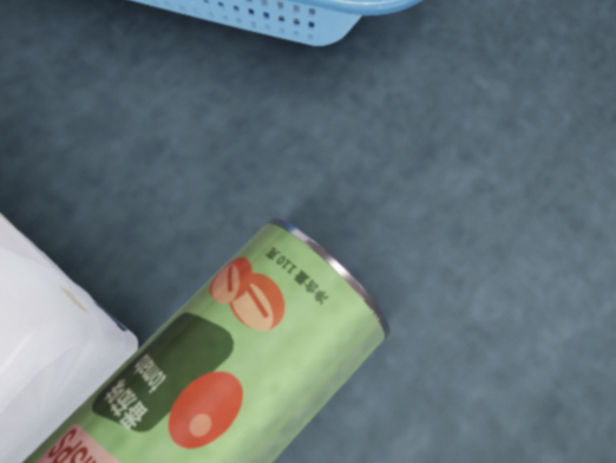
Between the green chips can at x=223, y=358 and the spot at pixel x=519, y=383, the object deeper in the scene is the spot at pixel x=519, y=383.
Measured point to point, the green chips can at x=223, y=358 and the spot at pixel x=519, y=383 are 15.2 cm apart.
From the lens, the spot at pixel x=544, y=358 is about 31.1 cm away.
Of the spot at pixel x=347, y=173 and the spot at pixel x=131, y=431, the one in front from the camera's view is the spot at pixel x=131, y=431.
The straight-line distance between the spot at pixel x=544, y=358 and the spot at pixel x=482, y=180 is 9.2 cm.
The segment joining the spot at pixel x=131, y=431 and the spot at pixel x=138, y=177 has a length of 13.6 cm.
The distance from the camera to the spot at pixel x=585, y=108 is 34.5 cm.
